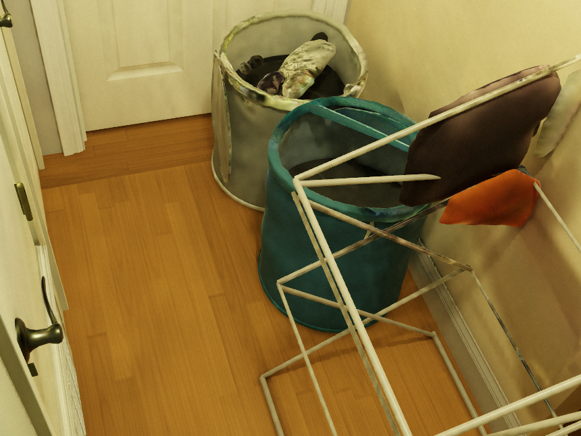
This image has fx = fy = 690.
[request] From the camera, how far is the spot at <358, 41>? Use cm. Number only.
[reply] 225
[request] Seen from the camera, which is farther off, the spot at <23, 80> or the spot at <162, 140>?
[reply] spot at <162, 140>
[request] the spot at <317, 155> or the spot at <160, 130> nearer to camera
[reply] spot at <317, 155>
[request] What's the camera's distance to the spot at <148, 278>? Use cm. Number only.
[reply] 207
